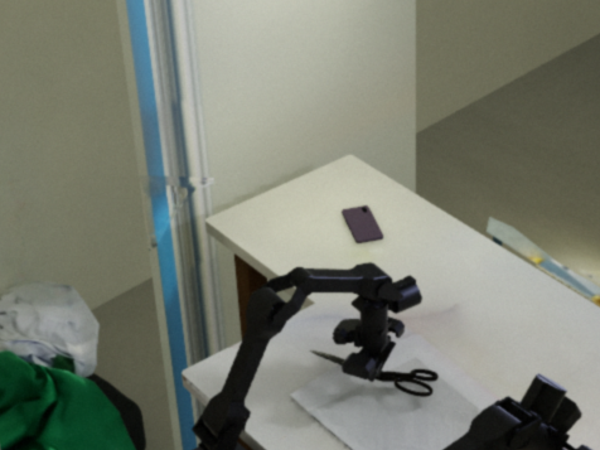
The camera sees the phone at (x=361, y=228) at a depth of 11.5 feet.
The photo places the black large scissors at (x=381, y=375) at a depth of 9.7 feet.
The 3D distance between the phone at (x=361, y=228) and the black large scissors at (x=381, y=375) comes to 2.0 feet.
Pixel (x=347, y=351) is at a depth of 10.2 feet.
